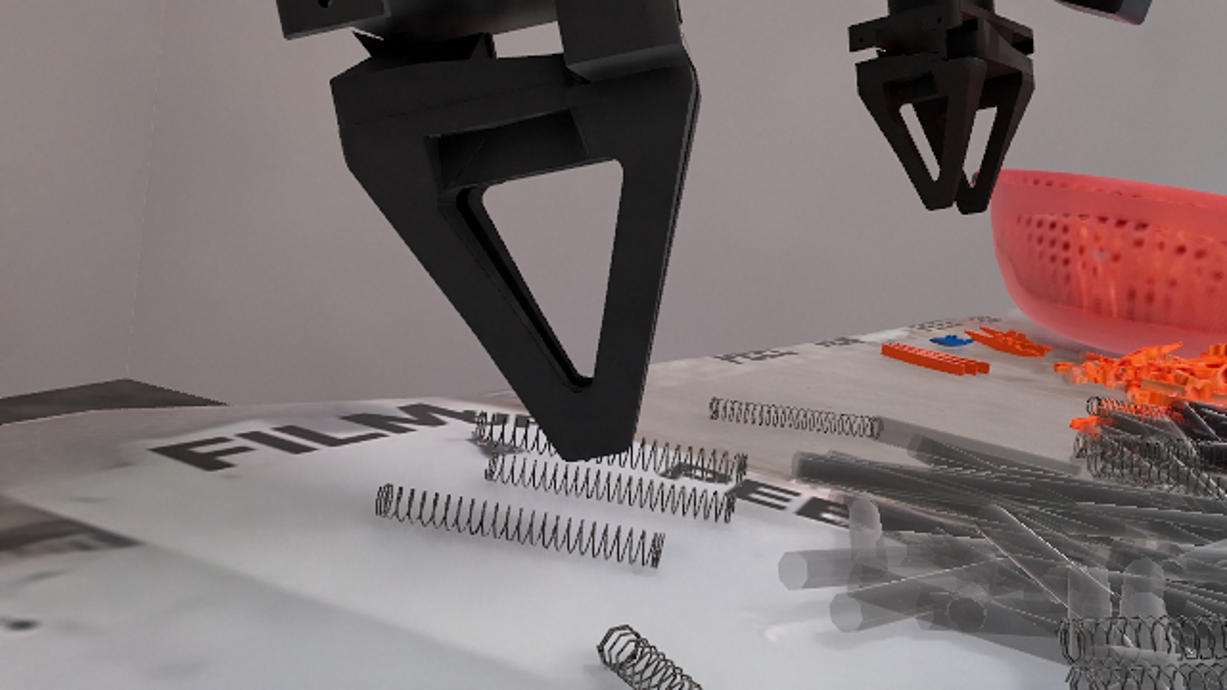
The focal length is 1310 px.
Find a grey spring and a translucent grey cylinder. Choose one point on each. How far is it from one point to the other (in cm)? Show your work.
Grey spring: at (742, 470), depth ≈ 26.9 cm
Translucent grey cylinder: at (902, 597), depth ≈ 23.7 cm
Gap across the image ≈ 3.2 cm
Depth gap = 26.9 - 23.7 = 3.2 cm
Total distance = sqrt(gap across the image^2 + depth gap^2) = sqrt(3.2^2 + 3.2^2) = 4.5 cm
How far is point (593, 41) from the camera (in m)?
0.22
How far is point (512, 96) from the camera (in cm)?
24.1
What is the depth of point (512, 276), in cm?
27.7
